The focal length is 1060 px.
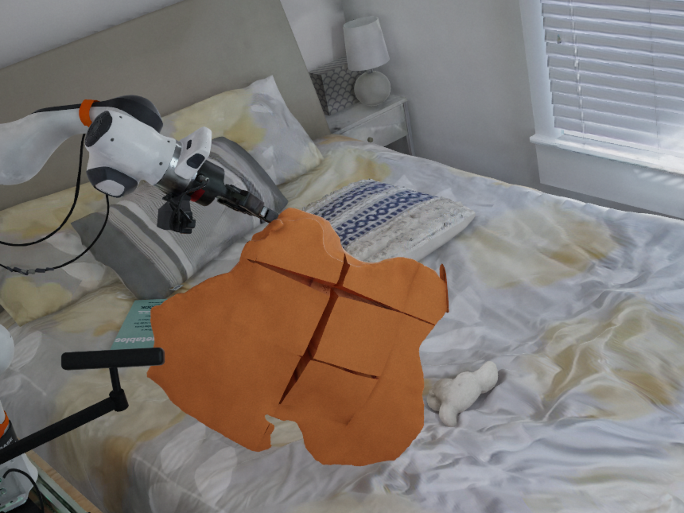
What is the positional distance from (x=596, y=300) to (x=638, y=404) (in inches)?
17.62

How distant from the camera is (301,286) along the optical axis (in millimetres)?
1886

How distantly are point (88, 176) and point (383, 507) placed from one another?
2.793 ft

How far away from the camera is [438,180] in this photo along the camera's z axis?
3.353 metres

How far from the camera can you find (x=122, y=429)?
8.200 feet

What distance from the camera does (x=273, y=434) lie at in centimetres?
239.1

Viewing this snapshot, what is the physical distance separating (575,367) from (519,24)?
5.209ft

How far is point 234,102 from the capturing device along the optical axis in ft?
11.610

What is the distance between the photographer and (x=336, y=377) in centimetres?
194.6

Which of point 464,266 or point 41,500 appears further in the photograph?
point 464,266

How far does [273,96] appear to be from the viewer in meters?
3.654

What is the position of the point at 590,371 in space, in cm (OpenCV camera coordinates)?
(54.0, 25.1, 231.8)

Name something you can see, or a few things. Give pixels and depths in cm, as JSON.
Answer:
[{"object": "white plush toy", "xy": [460, 392], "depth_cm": 231.6}, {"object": "orange cloth", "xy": [322, 357], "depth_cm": 191.9}]

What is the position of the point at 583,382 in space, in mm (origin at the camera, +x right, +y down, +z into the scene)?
(518, 270, 2289)

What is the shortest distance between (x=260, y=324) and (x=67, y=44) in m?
1.806

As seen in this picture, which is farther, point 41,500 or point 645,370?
point 645,370

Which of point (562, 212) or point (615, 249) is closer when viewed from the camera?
point (615, 249)

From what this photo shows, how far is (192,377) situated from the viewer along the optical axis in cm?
196.4
